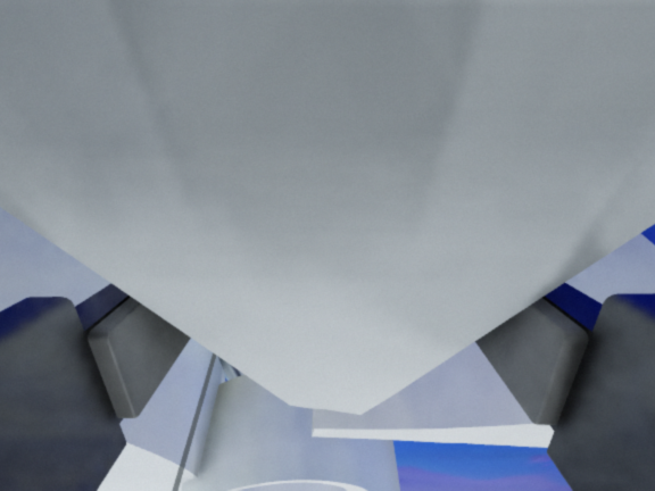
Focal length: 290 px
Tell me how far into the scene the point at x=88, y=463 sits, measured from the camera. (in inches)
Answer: About 1.6 in.
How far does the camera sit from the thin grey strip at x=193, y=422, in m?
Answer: About 0.263 m.
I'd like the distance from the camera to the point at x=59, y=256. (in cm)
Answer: About 18.8 cm.
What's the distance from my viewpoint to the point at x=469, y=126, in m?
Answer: About 0.028 m.
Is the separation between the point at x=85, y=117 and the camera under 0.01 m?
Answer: No.
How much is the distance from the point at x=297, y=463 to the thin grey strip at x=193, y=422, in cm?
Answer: About 10.5 cm.
